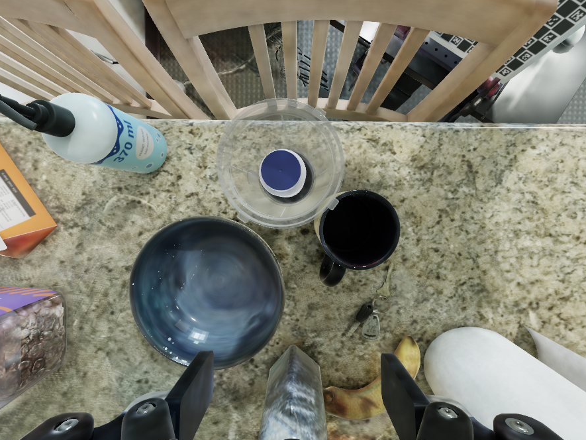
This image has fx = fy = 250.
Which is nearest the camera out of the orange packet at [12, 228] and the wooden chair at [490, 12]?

Looking at the orange packet at [12, 228] and the wooden chair at [490, 12], what sits nearer the lens is the wooden chair.

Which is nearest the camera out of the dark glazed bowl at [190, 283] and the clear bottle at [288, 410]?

Looking at the dark glazed bowl at [190, 283] and the clear bottle at [288, 410], what sits nearer the lens is the clear bottle.

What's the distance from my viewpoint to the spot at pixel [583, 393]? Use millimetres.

The spot at pixel [583, 393] appears at a camera distance of 242 mm.

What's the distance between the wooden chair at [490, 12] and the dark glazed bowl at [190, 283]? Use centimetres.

Measured in 3D, the distance from the wooden chair at [490, 12] to the dark glazed bowl at [190, 283] is 50.2 cm.

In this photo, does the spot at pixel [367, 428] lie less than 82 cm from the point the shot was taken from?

yes

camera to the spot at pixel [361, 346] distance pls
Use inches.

The estimated depth of the spot at pixel [361, 346] from the camera is 14.5 in.

